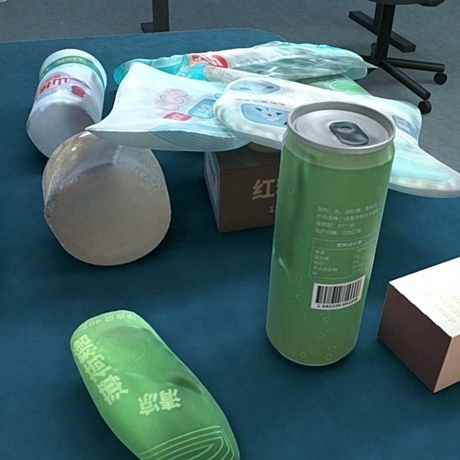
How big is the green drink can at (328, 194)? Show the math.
Actual size ≈ 15.0 cm
Endpoints: (296, 362), (347, 101)
Apparent size = √((347 − 296)² + (362 − 101)²) = 266 px
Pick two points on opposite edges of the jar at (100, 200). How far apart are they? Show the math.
Actual size ≈ 8.7 cm
Endpoints: (42, 183), (170, 221)
Apparent size = √((170 − 42)² + (221 − 183)²) = 134 px
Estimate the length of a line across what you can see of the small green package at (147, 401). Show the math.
Actual size ≈ 4.6 cm
Endpoints: (112, 431), (188, 368)
Apparent size = √((188 − 112)² + (431 − 368)²) = 99 px
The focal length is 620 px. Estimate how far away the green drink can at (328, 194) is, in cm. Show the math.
Distance = focal length × actual size ÷ apparent size = 620 × 15.0 ÷ 266 = 35.0 cm
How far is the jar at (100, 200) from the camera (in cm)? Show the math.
Distance = focal length × actual size ÷ apparent size = 620 × 8.7 ÷ 134 = 40.3 cm
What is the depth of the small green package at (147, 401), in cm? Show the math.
Distance = focal length × actual size ÷ apparent size = 620 × 4.6 ÷ 99 = 28.8 cm
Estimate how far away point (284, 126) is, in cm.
41.6
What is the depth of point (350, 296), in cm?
33.7
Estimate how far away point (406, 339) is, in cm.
36.6
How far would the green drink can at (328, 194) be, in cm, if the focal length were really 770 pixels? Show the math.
Distance = focal length × actual size ÷ apparent size = 770 × 15.0 ÷ 266 = 43.4 cm
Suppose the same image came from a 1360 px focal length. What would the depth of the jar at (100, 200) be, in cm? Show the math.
Distance = focal length × actual size ÷ apparent size = 1360 × 8.7 ÷ 134 = 88.3 cm
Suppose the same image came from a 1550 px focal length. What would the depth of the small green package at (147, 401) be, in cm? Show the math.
Distance = focal length × actual size ÷ apparent size = 1550 × 4.6 ÷ 99 = 72.0 cm
